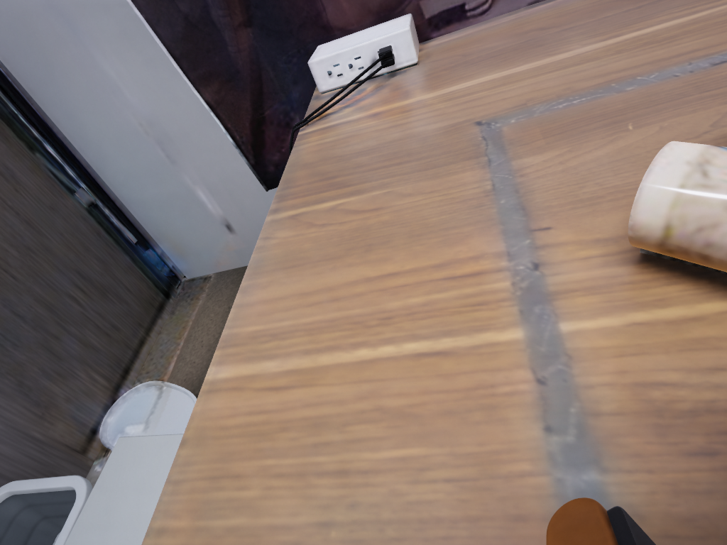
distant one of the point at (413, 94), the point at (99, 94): the point at (99, 94)
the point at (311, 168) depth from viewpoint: 18.6 in
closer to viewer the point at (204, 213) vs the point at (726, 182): the point at (726, 182)
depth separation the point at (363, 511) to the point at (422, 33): 16.3 in
